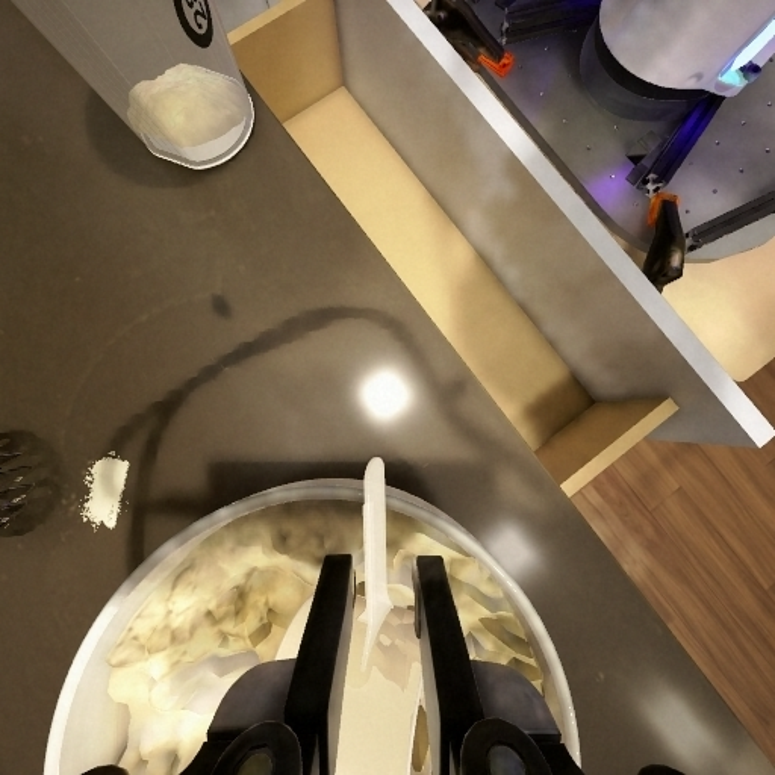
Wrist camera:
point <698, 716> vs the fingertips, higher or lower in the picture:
lower
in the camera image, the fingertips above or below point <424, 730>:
above
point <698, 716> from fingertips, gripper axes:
right 16.5 cm, down 12.8 cm, forward 5.3 cm
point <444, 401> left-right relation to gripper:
right
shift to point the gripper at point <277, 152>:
left 6.7 cm, up 18.2 cm
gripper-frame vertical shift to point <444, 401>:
up 3.2 cm
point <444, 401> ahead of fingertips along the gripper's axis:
9.4 cm
